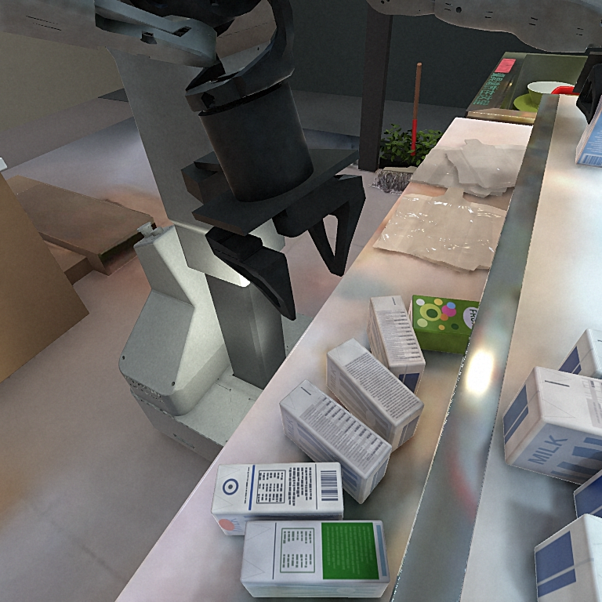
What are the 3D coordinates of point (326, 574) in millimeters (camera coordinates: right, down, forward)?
(18, 191, 261)

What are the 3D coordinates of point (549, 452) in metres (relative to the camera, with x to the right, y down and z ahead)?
(0.152, 0.093, 0.228)

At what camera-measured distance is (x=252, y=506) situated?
0.295 m

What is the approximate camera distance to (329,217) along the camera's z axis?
215.5 cm

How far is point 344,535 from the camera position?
277mm

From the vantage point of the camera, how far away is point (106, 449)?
1.213 meters

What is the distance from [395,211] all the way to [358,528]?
568 millimetres

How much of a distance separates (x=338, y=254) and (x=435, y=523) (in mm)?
197

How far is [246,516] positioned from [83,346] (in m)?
1.500

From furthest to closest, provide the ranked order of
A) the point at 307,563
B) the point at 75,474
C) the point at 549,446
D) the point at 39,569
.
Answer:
the point at 75,474 > the point at 39,569 > the point at 307,563 > the point at 549,446

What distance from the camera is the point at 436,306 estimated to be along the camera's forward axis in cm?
48.1

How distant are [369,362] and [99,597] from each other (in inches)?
41.08

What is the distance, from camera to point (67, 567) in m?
0.986

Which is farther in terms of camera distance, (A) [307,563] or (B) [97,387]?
(B) [97,387]

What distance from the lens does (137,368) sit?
0.990m

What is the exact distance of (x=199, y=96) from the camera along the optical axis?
19.9cm

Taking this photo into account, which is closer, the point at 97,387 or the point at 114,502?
the point at 114,502
